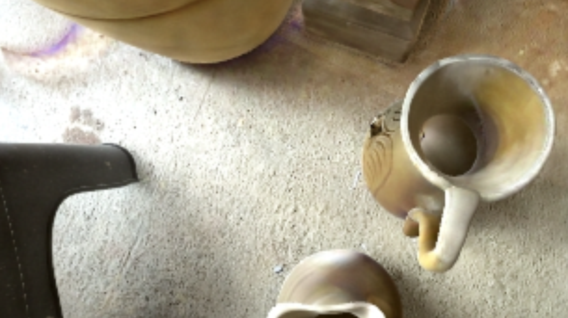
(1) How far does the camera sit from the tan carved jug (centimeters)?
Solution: 35.7 centimeters
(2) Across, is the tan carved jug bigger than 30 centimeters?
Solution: no
